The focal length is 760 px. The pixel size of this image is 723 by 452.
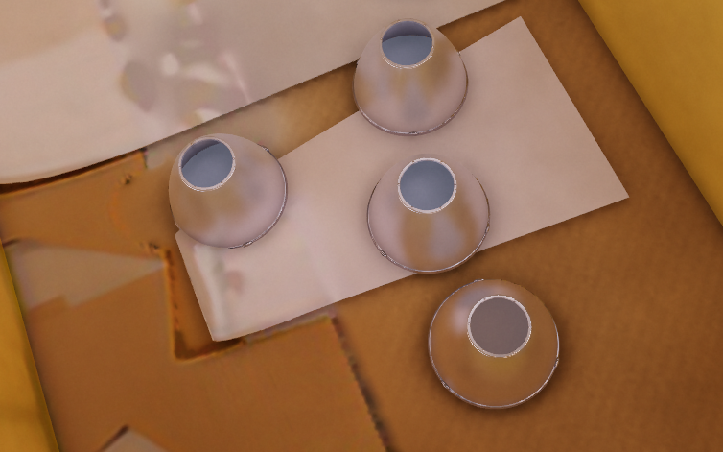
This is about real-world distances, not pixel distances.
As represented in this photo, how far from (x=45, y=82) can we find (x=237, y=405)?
242mm

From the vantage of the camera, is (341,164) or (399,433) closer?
(399,433)

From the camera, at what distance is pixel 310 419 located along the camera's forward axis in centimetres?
40.8

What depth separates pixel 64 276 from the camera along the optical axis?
0.450 m

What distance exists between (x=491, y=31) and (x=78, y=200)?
0.276 metres

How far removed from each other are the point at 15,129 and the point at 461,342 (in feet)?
1.007

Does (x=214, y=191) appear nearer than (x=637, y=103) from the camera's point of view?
Yes

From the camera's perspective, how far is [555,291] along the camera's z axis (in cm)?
41.8

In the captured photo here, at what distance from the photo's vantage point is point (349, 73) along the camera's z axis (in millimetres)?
477

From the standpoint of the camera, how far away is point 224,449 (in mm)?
407

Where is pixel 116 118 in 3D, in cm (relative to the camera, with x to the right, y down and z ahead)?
(-15.2, -6.6, 47.6)

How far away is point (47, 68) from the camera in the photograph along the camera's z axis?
49.2 cm

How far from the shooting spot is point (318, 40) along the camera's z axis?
48.3cm

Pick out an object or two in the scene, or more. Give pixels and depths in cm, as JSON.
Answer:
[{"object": "lamp reflector", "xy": [451, 328], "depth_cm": 38.0}]

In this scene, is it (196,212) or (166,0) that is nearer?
(196,212)

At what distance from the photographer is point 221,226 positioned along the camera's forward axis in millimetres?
422

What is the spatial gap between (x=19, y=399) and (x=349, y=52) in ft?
0.902

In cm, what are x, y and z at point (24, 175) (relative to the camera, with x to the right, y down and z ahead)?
(-20.3, -3.0, 46.4)
